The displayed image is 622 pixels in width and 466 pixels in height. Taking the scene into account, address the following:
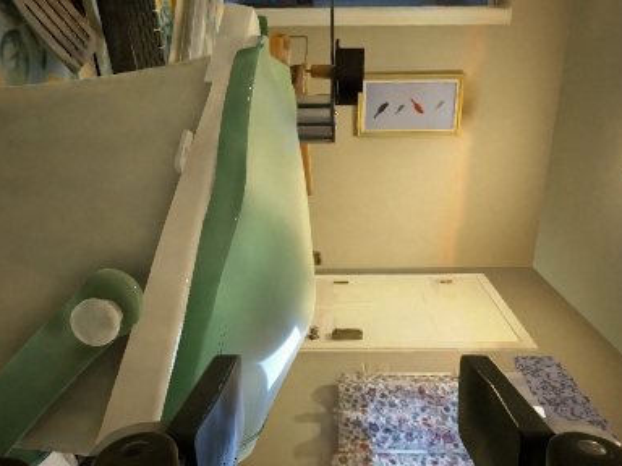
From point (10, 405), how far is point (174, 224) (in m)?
0.079

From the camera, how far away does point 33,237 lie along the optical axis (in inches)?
6.31

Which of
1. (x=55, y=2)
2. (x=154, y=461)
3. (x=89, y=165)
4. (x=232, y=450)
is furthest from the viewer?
(x=55, y=2)

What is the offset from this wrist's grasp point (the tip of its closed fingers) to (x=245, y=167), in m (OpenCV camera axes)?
(-0.033, -0.063, 0.036)

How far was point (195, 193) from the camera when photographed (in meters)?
0.147

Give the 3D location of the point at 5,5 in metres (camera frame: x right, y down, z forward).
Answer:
(-0.250, -0.187, 0.375)

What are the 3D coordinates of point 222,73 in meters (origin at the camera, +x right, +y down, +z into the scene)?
(-0.032, -0.058, 0.163)

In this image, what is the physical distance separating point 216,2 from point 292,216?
0.803 m

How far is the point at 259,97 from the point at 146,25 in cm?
48.5

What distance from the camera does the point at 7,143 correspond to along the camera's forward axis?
174 mm

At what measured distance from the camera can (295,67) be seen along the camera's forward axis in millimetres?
1270

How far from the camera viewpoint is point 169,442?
0.231ft

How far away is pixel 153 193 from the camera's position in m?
0.158

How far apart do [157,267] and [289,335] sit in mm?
92

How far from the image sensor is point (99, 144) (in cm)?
16.8

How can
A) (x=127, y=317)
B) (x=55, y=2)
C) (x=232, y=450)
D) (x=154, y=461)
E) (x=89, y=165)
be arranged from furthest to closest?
1. (x=55, y=2)
2. (x=89, y=165)
3. (x=127, y=317)
4. (x=232, y=450)
5. (x=154, y=461)

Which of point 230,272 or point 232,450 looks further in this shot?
point 230,272

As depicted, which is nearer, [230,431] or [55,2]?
[230,431]

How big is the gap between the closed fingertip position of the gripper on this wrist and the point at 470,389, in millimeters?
31

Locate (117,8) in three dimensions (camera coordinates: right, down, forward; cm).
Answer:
(-20.9, -24.2, 48.8)

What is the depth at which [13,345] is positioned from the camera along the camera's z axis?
0.161 m

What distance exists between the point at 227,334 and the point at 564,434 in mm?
115

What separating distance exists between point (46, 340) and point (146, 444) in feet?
0.308

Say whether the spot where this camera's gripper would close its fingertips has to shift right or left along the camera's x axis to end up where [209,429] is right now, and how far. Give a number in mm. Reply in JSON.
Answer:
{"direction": "left", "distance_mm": 29}

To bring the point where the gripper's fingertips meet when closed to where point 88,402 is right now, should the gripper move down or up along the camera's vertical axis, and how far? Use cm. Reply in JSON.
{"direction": "down", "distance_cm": 1.9}

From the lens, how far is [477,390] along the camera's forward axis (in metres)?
0.097
